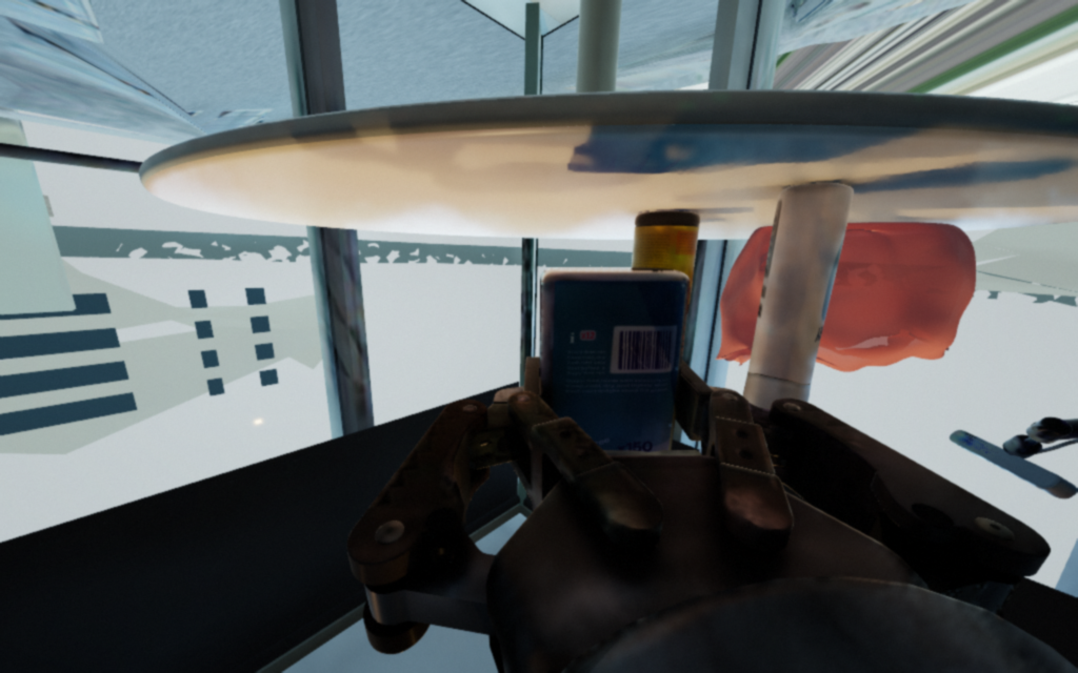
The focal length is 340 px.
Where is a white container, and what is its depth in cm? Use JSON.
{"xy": [813, 257], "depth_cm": 15.3}
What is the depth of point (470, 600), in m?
0.065
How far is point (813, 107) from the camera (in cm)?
8.6
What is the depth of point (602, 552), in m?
0.068
